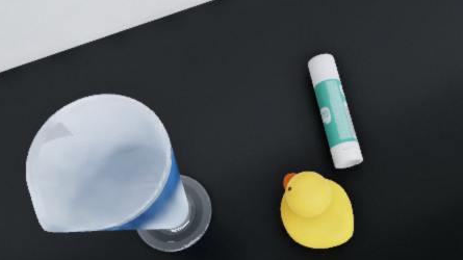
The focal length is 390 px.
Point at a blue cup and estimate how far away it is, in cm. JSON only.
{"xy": [140, 188], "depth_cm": 22.9}
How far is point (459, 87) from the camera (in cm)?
29.5
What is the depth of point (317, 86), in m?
0.276
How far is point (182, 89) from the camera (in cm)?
29.0
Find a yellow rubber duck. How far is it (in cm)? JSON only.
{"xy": [304, 197], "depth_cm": 22.4}
